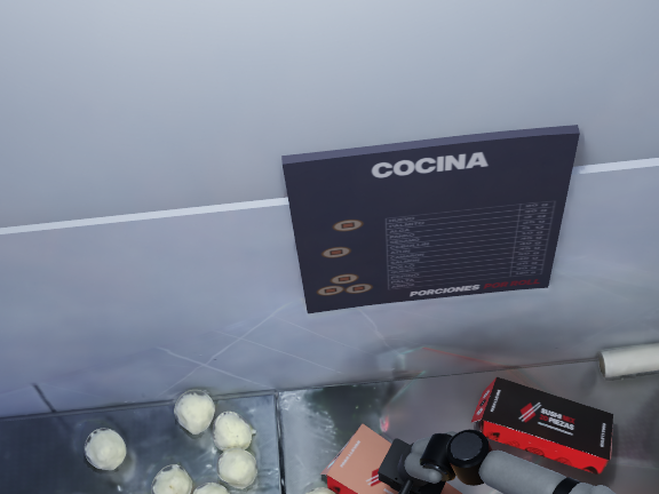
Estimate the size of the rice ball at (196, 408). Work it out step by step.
Physical span ≈ 7.1 cm
Endpoints: (180, 425), (209, 396)
Span in pixels = √((209 − 180)² + (425 − 396)²) = 41 px
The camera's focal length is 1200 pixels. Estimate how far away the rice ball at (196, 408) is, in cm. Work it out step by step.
Distance from the camera = focal length × physical span / span in pixels = 1200 × 7.1 / 41 = 207.8 cm
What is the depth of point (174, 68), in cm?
138.3
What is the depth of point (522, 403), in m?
2.05
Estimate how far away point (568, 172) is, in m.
1.61
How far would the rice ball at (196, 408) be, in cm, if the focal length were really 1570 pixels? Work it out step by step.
Distance from the camera = focal length × physical span / span in pixels = 1570 × 7.1 / 41 = 271.9 cm
